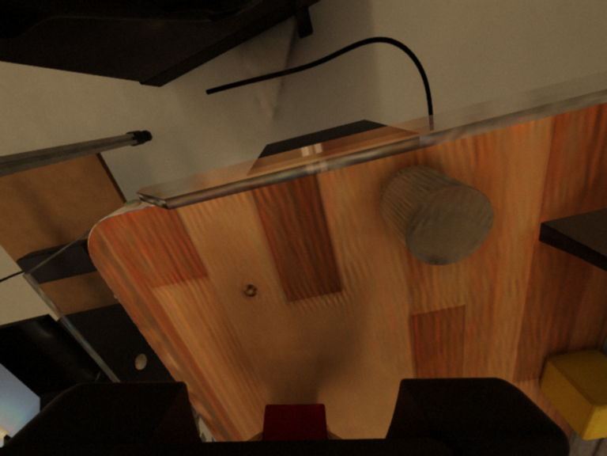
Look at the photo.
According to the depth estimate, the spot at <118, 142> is 48.7 centimeters from the camera.
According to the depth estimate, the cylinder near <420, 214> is 8.0 centimeters from the camera.
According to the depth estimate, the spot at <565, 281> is 13.0 centimeters from the camera.
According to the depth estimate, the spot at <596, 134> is 10.1 centimeters from the camera.
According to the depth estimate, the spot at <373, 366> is 15.3 centimeters from the camera.
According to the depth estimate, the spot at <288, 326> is 13.8 centimeters from the camera.
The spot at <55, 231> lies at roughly 50.8 centimeters from the camera.
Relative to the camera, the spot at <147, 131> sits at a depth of 57.5 centimeters.
